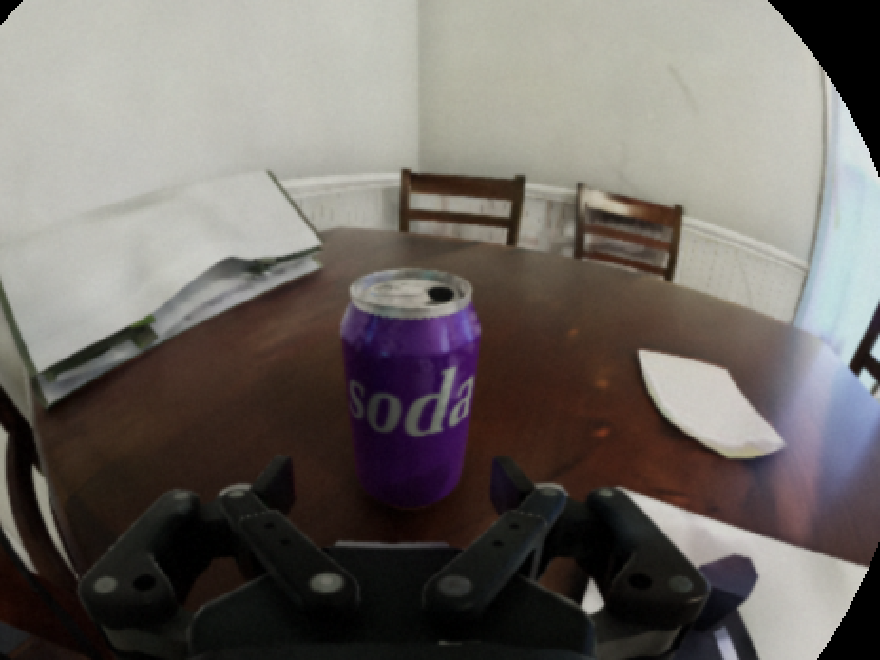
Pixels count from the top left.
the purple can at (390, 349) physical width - 2.4 in
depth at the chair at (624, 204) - 40.4 in
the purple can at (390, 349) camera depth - 5.4 in
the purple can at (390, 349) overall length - 5.1 in
